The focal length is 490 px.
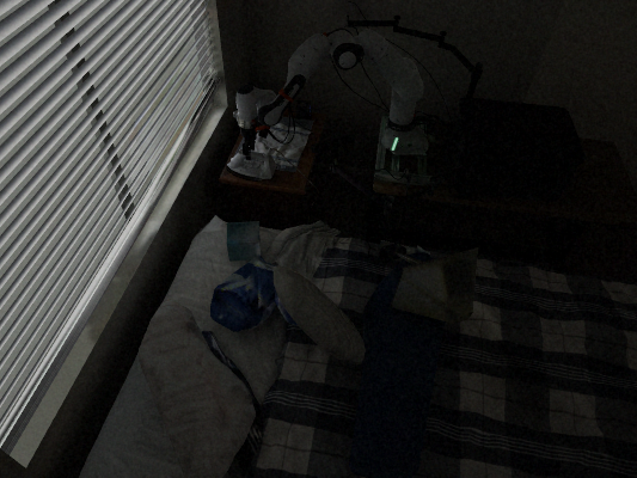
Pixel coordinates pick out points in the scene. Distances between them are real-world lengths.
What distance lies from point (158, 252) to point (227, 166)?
1.943ft

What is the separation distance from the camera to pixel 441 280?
1594 mm

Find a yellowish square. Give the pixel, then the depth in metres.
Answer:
[417, 286], 1.594 metres

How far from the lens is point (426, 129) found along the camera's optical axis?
8.090 feet

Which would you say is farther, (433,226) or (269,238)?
(433,226)

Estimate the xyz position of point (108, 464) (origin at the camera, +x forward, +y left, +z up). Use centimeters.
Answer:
(146.2, 62.6, -67.0)

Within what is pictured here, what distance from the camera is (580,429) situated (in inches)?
62.02

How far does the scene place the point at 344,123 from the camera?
10.158 feet

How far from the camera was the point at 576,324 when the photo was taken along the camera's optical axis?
1.818m

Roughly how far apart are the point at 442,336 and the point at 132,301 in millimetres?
1159

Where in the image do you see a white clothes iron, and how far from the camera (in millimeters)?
(259, 171), 2336 millimeters

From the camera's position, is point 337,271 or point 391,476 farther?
point 337,271

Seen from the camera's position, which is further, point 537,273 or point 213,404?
point 537,273

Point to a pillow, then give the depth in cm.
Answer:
(317,316), 144.9 cm

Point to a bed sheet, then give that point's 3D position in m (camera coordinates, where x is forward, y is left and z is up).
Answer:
(298,251), at (2.004, 0.083, -0.051)

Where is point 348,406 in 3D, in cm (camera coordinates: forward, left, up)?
(157.3, -9.6, -53.9)

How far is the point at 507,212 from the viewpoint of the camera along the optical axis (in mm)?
3177

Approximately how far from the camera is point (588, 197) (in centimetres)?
223.0

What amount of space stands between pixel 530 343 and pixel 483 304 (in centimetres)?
21.1

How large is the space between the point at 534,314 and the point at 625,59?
156.5cm

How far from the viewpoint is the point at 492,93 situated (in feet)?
9.065
